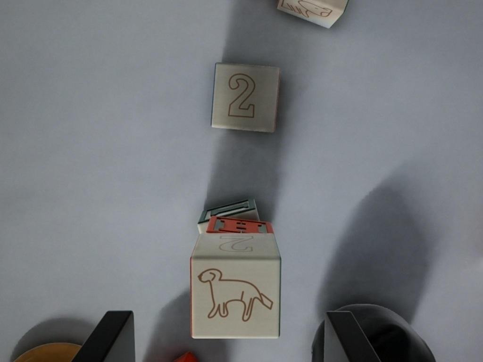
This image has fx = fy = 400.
What is the forward (approach-axis) distance from the jaw tips to the cube at (x=246, y=109)? I need it in inches. Number only.
3.1
how much left or right till im lined up with the cube at (x=246, y=109)
I need it in inches. Number only. Count right as positive.
0.2
The gripper tips — how far from the spot at pixel (x=312, y=153)? I need it in inches. Number only.
5.0
